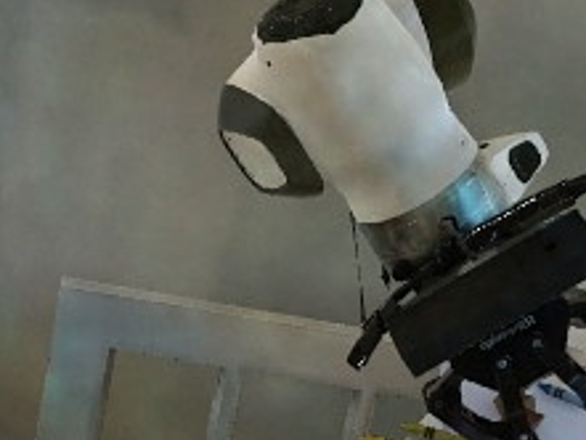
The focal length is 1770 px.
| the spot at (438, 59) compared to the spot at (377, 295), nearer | spot at (438, 59) |
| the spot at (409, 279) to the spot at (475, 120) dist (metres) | 0.776 |
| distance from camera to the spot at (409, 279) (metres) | 1.037 |
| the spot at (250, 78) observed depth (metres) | 1.088 |
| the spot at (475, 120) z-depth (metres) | 1.792 |
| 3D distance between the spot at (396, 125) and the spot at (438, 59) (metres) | 0.121 |
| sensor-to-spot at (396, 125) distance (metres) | 1.021 |
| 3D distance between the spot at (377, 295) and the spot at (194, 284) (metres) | 0.210 |
